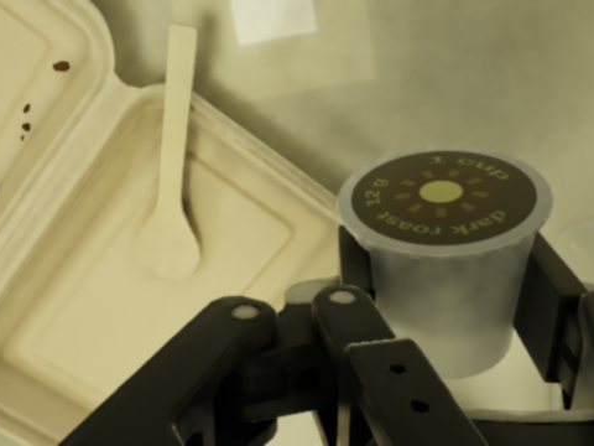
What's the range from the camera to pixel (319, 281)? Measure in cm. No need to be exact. 14 centimeters
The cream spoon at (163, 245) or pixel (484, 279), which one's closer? Pixel (484, 279)
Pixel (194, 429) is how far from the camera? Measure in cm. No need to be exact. 10 centimeters
